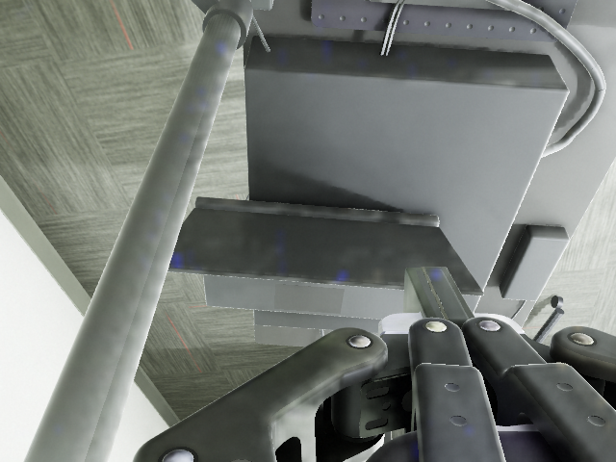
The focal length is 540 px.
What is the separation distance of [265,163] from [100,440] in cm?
51.5

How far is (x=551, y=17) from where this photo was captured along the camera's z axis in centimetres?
62.6

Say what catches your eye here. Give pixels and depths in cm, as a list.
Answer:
- power brick [534, 268]: 91.5 cm

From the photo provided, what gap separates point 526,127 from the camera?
65.8 centimetres

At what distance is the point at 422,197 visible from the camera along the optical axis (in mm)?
744

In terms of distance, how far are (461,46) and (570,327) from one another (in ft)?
2.062

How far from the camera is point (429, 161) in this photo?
0.700 m

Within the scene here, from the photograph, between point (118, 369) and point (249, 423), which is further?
point (118, 369)

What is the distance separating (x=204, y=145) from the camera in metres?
0.395

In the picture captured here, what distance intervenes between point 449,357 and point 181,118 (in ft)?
1.055

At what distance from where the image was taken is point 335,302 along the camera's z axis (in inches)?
34.94

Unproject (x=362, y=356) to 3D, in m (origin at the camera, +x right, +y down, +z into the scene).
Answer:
(0.011, 0.026, 0.115)

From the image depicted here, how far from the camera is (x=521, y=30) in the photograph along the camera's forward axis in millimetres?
652

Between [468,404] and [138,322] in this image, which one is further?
[138,322]

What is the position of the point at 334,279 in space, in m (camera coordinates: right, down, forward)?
(0.027, 0.049, 0.552)

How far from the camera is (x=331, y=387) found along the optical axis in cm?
10.9

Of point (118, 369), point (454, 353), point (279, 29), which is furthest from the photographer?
point (279, 29)

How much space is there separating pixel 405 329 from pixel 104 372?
6.62 inches
